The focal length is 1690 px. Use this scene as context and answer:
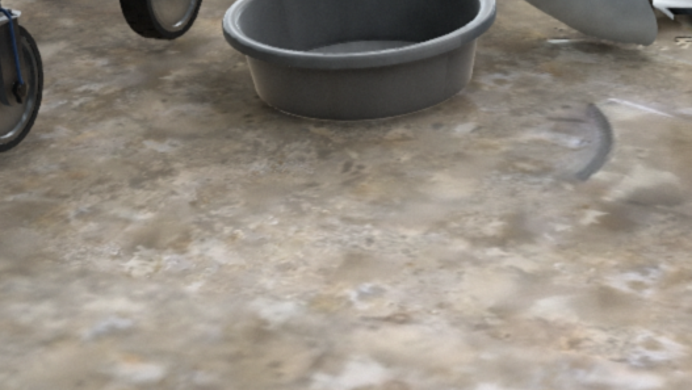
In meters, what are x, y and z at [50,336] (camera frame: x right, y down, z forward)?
(-0.292, 0.140, 1.668)

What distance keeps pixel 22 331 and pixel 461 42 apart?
0.685 meters

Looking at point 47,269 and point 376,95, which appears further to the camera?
point 376,95

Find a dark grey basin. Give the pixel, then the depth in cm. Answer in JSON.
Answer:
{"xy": [390, 57], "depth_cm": 202.6}

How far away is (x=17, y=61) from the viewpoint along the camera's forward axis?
1.996 m

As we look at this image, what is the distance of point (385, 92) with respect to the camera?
2.075m

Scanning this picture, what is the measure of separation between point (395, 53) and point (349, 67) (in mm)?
58

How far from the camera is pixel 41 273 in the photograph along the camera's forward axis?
5.878 ft

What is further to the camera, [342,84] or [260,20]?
[260,20]

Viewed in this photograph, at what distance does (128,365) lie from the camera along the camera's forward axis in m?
1.607

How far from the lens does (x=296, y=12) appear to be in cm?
231.2

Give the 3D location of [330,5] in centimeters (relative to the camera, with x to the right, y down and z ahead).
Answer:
(-2.2, -26.2, 233.1)

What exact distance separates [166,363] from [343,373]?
0.570ft

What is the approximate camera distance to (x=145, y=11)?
228.9cm

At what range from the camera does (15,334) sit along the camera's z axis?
1.678 m

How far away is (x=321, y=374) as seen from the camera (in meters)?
1.566

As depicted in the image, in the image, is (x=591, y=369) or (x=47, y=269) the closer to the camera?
(x=591, y=369)

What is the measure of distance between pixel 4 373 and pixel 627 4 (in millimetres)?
1023
